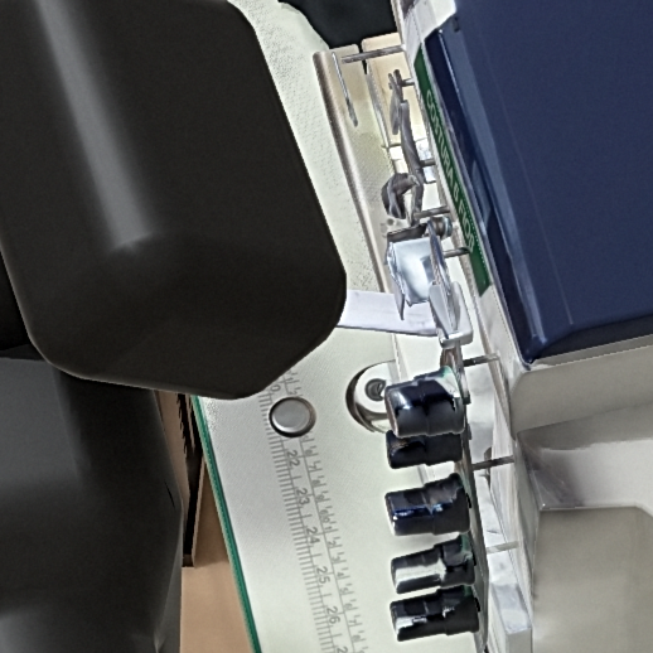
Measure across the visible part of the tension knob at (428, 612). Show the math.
Real span ~ 4.6 cm
Edge pixels: (390, 617), (480, 607)
Apparent span = sqrt((480 - 390)**2 + (617 - 607)**2) = 91 px
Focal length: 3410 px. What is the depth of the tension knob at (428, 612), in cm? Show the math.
Depth = focal length * real span / apparent span = 3410 * 4.6 / 91 = 172.4 cm
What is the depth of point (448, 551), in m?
1.69
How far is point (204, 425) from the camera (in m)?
1.95
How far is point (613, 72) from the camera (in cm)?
167.9
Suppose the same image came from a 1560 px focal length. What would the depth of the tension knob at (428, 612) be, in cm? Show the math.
Depth = focal length * real span / apparent span = 1560 * 4.6 / 91 = 78.9 cm
